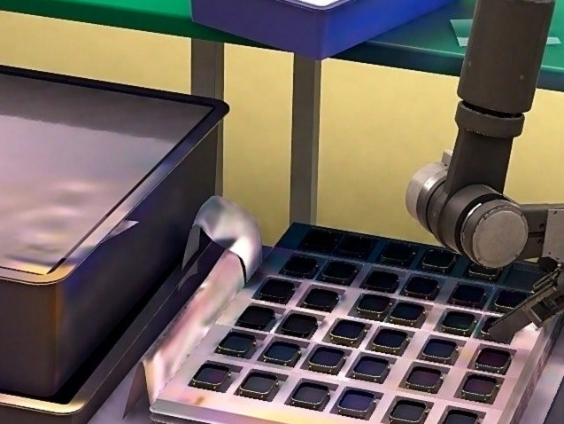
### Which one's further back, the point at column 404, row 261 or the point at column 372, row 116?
The point at column 372, row 116.

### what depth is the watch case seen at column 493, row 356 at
260 centimeters.

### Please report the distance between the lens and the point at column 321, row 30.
257 centimeters.

